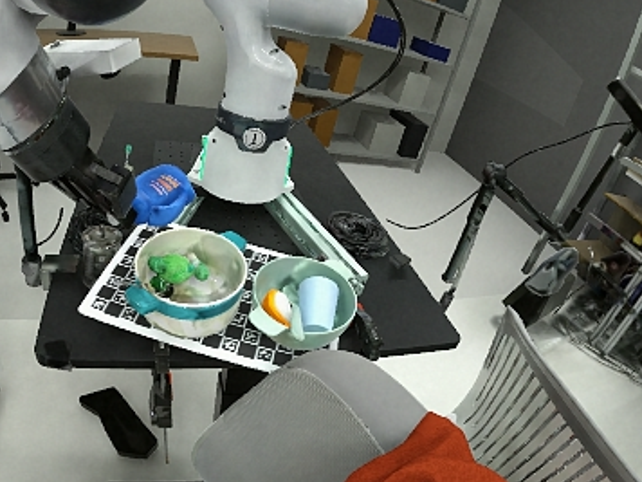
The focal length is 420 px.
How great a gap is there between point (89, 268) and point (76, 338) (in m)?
0.10

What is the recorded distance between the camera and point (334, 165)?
43.56 inches

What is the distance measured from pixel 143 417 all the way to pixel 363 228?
0.91m

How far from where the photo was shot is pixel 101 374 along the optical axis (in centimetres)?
122.6

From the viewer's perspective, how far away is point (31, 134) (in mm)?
278

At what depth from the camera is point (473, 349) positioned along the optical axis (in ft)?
5.89

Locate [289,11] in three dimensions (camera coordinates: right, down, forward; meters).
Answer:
(-0.046, -0.318, 0.530)

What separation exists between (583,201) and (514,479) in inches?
20.62

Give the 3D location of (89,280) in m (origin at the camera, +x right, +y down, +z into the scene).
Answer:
(-0.310, 0.052, 0.508)

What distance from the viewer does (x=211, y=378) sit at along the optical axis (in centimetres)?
135.1

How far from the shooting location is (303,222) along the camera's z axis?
700mm

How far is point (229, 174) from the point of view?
663 millimetres

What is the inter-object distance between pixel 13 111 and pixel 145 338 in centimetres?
31.9

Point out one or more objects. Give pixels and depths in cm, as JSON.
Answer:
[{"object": "blue bottle", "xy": [157, 195], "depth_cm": 46.9}, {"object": "green toy", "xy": [175, 262], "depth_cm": 47.0}, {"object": "white teal-handled container", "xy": [206, 311], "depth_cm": 41.1}]

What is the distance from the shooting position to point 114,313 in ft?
1.42

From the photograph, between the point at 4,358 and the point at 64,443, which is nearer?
the point at 64,443

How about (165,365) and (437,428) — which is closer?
(437,428)
